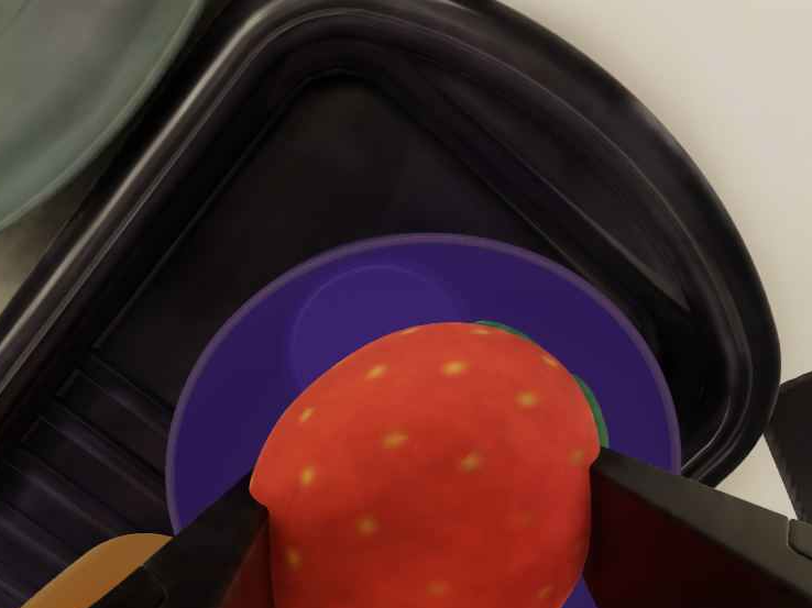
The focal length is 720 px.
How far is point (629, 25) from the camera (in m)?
0.169
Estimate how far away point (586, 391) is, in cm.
10.6
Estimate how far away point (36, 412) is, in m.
0.194
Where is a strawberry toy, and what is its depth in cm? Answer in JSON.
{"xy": [443, 563], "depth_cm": 8.2}
